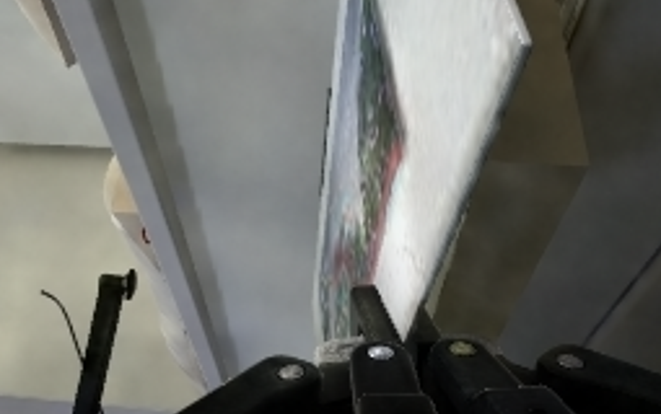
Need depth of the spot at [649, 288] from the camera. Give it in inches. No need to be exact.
The depth is 11 in.

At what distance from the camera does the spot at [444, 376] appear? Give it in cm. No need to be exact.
It's 12 cm away.

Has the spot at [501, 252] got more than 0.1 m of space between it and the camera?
Yes

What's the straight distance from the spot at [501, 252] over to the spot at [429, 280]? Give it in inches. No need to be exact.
Best guess: 3 in.

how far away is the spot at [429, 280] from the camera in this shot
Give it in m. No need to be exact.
It's about 0.12 m away.

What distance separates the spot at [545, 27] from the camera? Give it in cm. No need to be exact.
17 cm.

